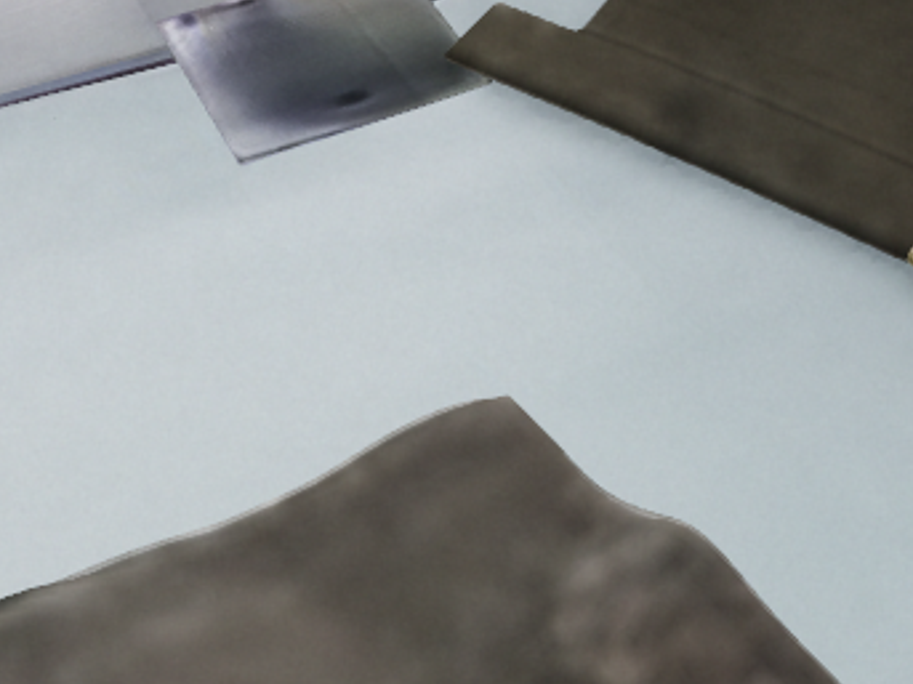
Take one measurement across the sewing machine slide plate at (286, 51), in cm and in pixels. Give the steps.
Real size ≈ 6.4 cm
Opposite edges: (197, 94), (441, 14)
Size in pixels = √((441 − 197)² + (94 − 14)²) = 257 px
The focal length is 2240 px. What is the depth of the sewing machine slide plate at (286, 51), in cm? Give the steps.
Distance from the camera = focal length × real size / size in pixels = 2240 × 6.4 / 257 = 55.8 cm
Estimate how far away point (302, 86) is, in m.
0.520
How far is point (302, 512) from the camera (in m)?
0.276
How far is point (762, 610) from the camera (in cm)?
25.7
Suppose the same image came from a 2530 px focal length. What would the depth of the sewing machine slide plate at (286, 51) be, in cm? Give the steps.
Distance from the camera = focal length × real size / size in pixels = 2530 × 6.4 / 257 = 63.0 cm
